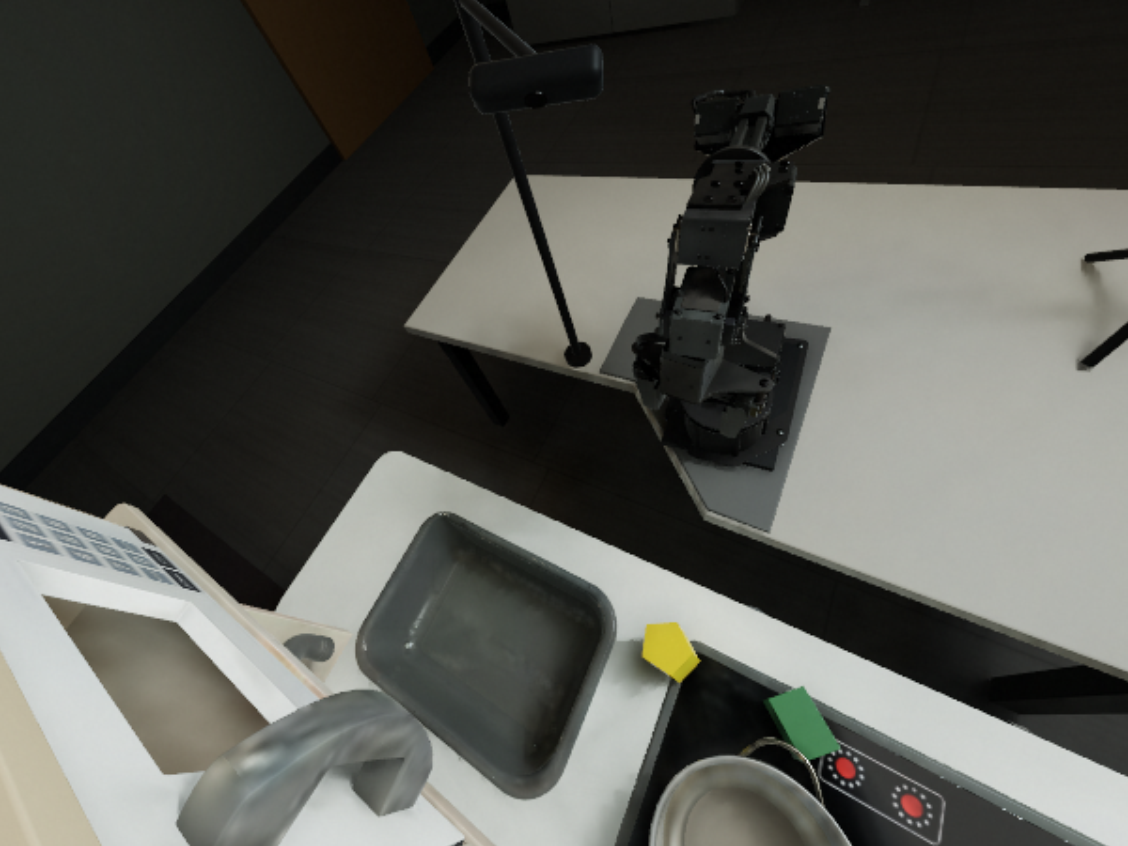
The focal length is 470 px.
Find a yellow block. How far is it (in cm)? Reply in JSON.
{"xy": [670, 657], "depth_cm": 36.6}
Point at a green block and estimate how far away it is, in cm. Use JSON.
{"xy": [798, 707], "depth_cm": 32.8}
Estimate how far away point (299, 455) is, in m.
1.450
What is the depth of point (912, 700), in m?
0.341
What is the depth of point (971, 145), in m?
1.283
